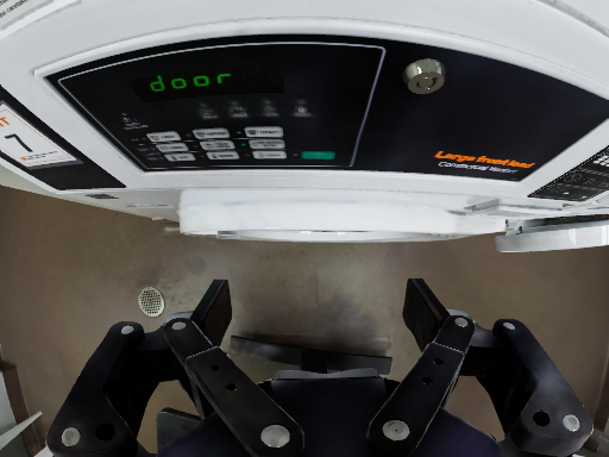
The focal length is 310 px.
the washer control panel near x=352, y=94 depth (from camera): 6 inches
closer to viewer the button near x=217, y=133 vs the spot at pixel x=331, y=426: The spot at pixel x=331, y=426
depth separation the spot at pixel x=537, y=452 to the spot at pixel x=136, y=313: 43 inches
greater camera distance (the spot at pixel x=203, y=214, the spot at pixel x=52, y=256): The spot at pixel x=52, y=256
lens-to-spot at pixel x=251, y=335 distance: 45 inches
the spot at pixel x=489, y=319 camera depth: 45 inches
